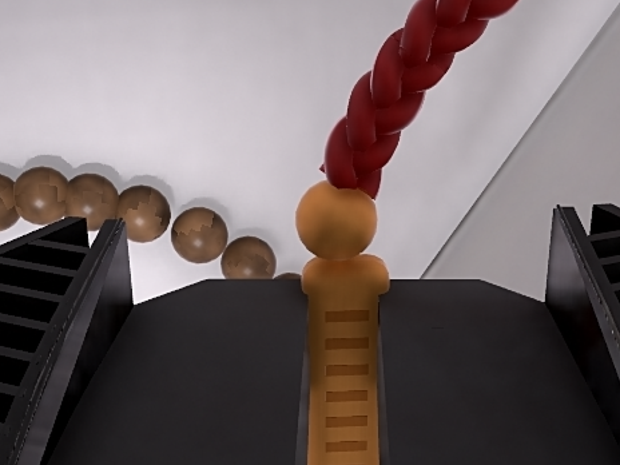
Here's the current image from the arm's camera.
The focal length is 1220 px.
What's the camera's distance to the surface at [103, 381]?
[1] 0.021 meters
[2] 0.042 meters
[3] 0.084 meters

[3] 0.084 meters

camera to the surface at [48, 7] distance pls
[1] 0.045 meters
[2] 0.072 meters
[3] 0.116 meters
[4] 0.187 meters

[4] 0.187 meters

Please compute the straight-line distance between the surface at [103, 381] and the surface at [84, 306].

0.006 meters

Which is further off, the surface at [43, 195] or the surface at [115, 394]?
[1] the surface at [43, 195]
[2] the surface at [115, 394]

[1] the surface at [43, 195]

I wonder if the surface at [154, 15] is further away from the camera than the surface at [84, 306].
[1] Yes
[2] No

[1] Yes

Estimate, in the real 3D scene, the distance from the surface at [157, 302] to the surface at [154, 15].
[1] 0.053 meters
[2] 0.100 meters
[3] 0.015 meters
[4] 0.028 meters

[2] 0.100 meters

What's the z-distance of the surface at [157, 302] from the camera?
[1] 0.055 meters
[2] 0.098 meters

[2] 0.098 meters

